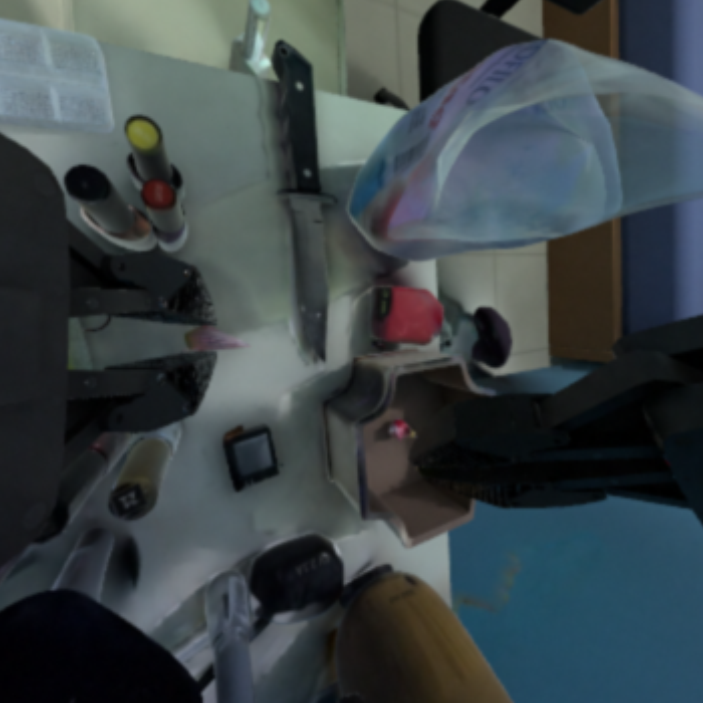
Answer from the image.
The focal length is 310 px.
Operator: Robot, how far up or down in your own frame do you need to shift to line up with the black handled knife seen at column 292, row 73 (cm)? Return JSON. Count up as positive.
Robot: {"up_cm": 19.5}
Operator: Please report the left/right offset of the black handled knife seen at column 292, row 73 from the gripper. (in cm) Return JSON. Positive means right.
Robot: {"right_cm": 4.8}
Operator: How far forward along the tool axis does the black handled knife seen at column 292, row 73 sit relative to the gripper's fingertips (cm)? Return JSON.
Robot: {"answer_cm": 2.5}
